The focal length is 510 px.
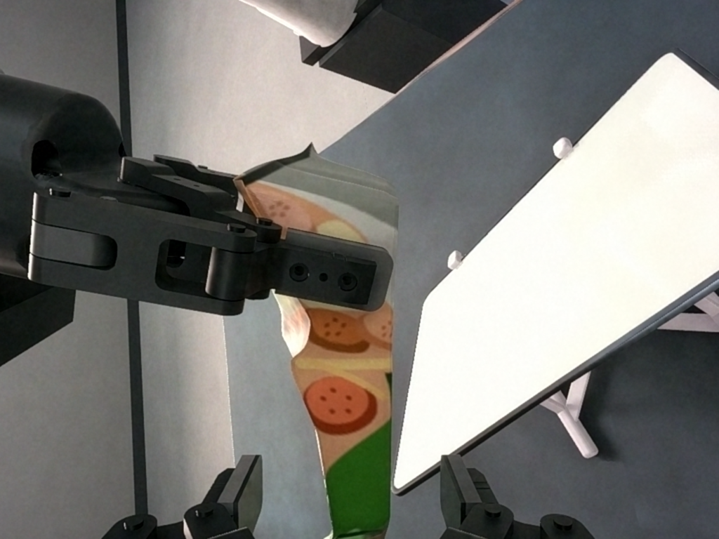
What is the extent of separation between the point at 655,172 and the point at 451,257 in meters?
0.226

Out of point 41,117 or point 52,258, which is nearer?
point 52,258

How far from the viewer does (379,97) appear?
176.9cm

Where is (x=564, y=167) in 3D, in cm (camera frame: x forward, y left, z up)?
(39.9, -16.0, 8.0)

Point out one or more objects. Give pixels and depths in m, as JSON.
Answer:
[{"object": "white folding stand", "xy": [574, 403], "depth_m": 0.418}, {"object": "white board", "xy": [579, 235], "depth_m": 0.321}]

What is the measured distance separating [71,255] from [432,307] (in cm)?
38.4

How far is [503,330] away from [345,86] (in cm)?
175.1

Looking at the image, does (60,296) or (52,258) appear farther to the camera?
(60,296)

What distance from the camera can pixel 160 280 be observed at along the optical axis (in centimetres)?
14.6

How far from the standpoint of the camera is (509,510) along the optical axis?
0.150m

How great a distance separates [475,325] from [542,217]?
96mm

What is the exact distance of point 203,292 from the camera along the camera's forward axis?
0.148 m

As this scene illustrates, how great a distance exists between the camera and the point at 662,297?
0.746 feet

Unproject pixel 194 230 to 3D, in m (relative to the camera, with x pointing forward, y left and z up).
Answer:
(0.139, 0.045, 0.011)

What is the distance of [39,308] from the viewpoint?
229 millimetres

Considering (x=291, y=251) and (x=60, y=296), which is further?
(x=60, y=296)

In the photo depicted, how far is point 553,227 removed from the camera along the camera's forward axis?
35.9cm

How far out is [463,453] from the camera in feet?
0.995
